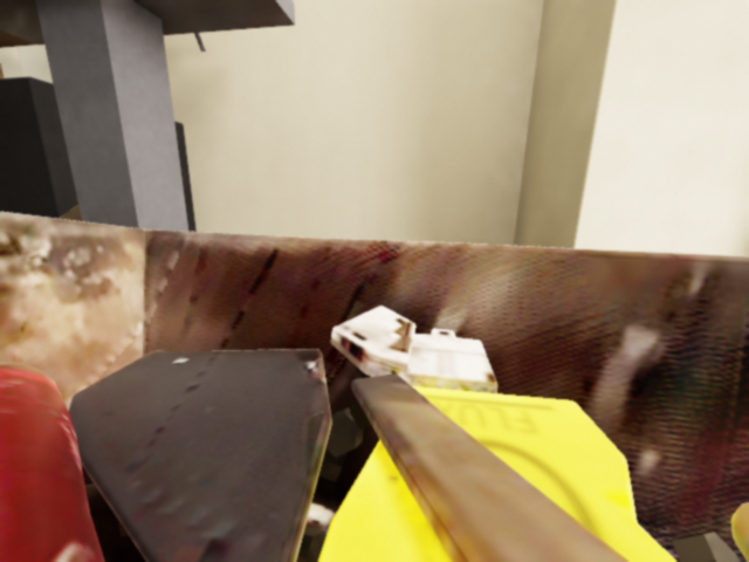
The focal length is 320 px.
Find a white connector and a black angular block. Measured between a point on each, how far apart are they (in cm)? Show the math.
White connector: pixel (433, 358), depth ≈ 7.5 cm
Black angular block: pixel (248, 453), depth ≈ 6.2 cm
Difference across the image ≈ 4.1 cm
Depth difference = 7.5 - 6.2 = 1.3 cm
Total distance = √(difference across the image² + depth difference²) = √(4.1² + 1.3²) = 4.3 cm
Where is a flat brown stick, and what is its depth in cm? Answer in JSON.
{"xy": [490, 523], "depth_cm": 2.5}
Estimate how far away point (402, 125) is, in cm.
115.6
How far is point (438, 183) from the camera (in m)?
1.18
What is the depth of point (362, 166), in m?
1.22
